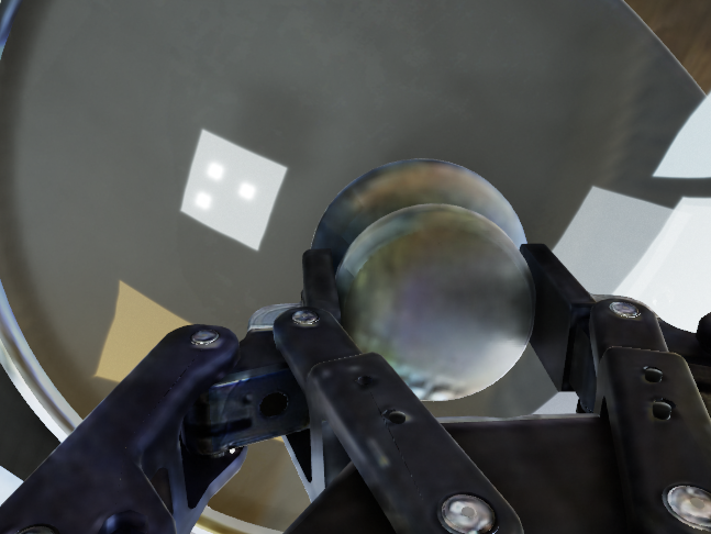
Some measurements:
Which of pixel (622,411) and pixel (481,366) is at the greater distance from the camera? pixel (481,366)
Pixel (434,258) — depth? roughly 143 millimetres
camera to pixel (524,279) longer than camera to pixel (197,341)? yes
What's the z-distance of pixel (180,471) from the camera? roughly 99 millimetres
